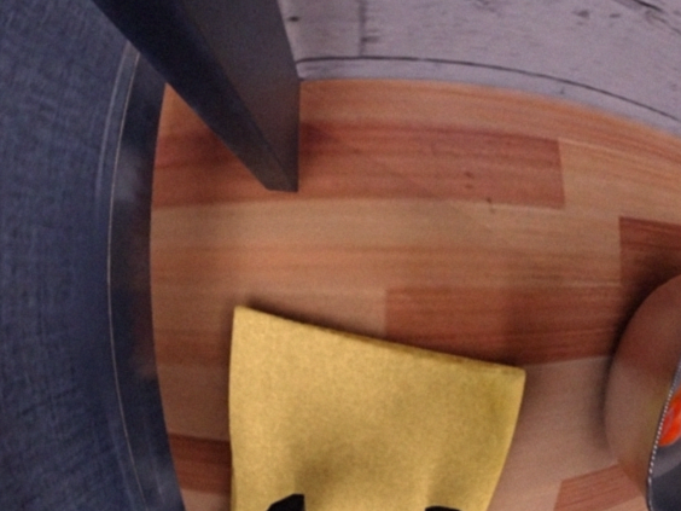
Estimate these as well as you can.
- How far does the camera sit from the metal bowl at pixel 646,364? Answer in cm. Round it.
- 8 cm
- is the spot at 623,204 closer than 8.9 cm to the camera
(yes/no)
- no
- Give me the direct distance from the spot at 230,321 to the metal bowl at pixel 646,364. Answer in cm. Round it.
- 15 cm
- Could you check if the spot at 680,239 is closer to the camera than 8 cm? (yes/no)
- no
- am i right that the spot at 629,401 is further from camera than the spot at 517,489
(yes/no)
- no
